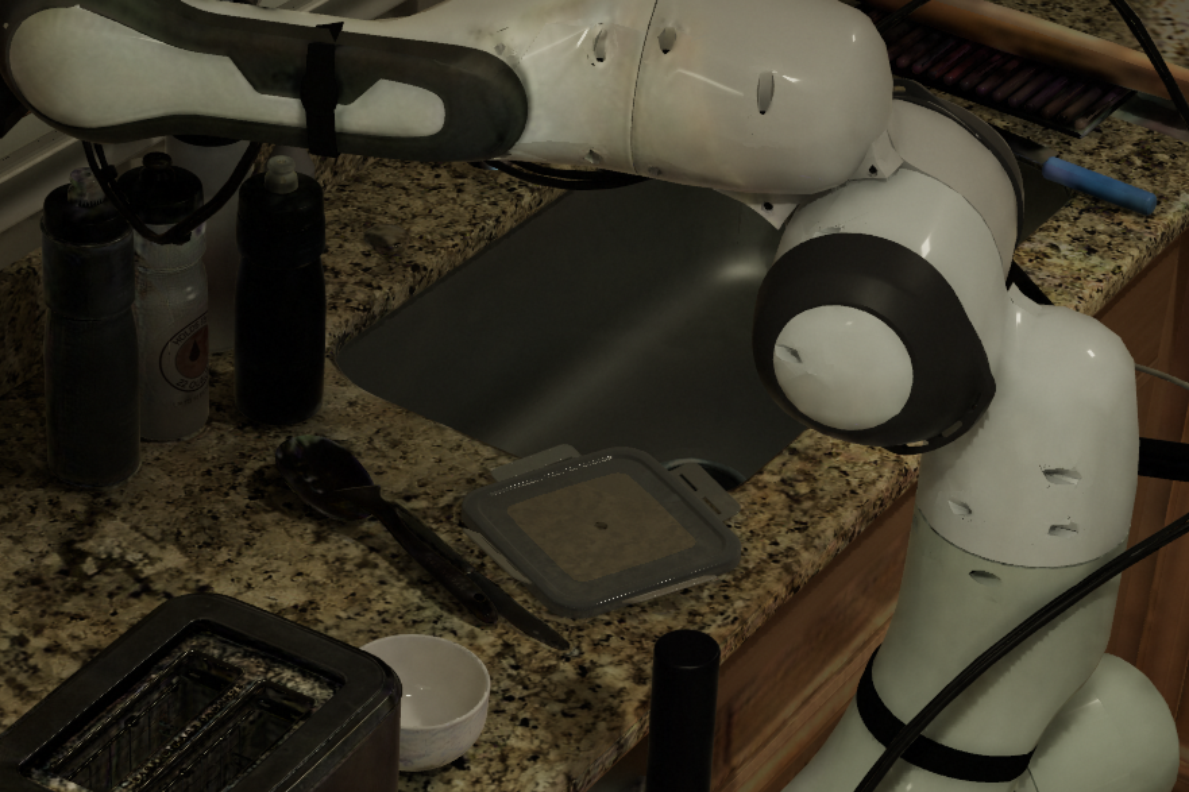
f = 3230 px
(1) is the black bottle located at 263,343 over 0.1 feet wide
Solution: yes
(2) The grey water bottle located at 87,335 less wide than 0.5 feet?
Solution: yes
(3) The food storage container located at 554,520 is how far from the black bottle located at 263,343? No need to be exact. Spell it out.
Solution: one foot
